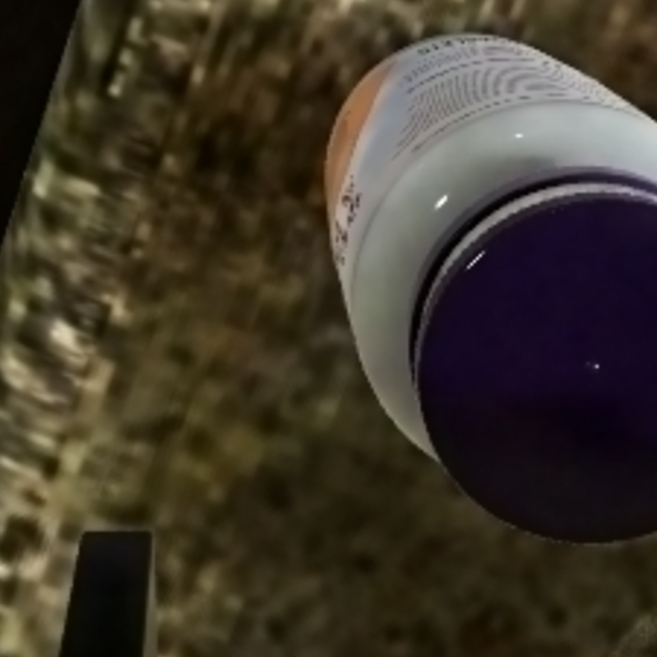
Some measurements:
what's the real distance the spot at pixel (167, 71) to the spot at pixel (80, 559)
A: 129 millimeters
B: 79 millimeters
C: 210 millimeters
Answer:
A
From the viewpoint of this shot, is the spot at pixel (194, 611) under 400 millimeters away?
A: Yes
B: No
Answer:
A
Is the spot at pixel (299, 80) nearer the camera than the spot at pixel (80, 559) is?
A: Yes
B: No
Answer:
B
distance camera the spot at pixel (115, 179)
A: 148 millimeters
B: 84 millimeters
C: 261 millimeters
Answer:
C
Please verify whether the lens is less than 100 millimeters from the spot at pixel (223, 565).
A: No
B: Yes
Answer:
A
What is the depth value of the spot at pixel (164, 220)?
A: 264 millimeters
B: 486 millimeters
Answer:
A
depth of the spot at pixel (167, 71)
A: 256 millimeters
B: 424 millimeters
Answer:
A
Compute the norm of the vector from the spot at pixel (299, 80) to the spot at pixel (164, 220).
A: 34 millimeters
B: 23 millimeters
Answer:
A
